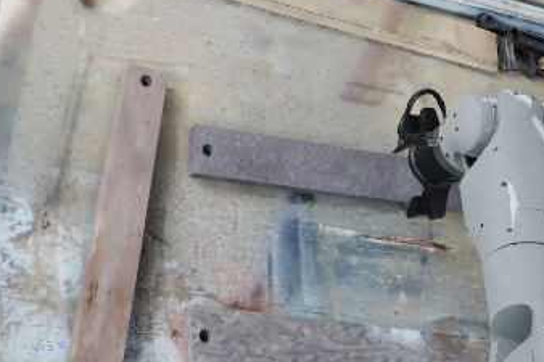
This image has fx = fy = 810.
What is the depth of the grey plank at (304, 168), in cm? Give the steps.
Physical size ≈ 7.4 cm
Edge pixels: (301, 192), (309, 141)
Size in pixels = sqrt((309 - 301)^2 + (192 - 141)^2) = 52 px
Distance from the camera = focal length * physical size / size in pixels = 810 * 7.4 / 52 = 115.3 cm
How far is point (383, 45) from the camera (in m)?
1.287
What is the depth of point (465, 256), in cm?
117.9
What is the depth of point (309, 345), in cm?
101.1
